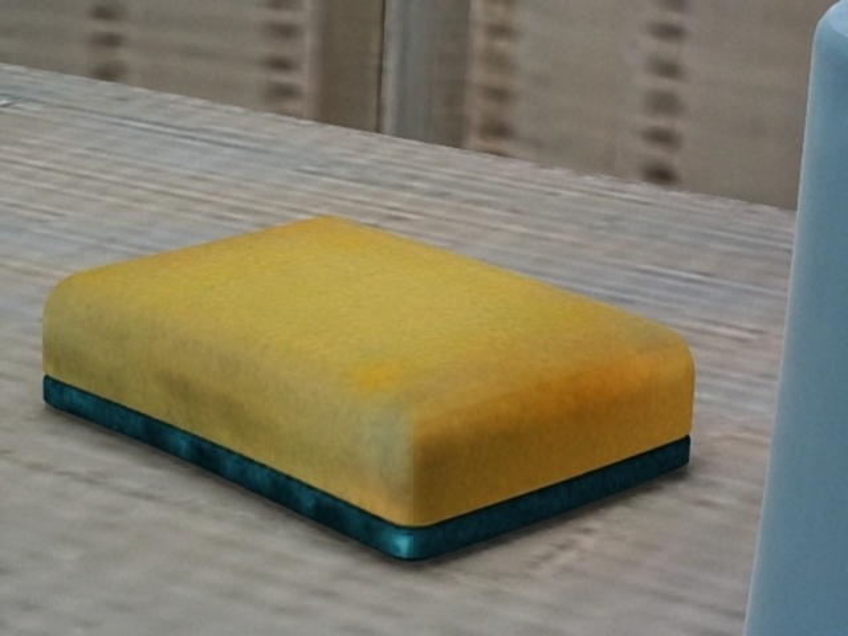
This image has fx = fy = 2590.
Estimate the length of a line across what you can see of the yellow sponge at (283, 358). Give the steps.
Physical size ≈ 11.3 cm
Edge pixels: (58, 283), (649, 480)
Apparent size = sqrt((649 - 58)^2 + (480 - 283)^2) = 623 px
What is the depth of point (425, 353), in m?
0.432
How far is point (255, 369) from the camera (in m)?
0.438
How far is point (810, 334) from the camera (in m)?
0.314
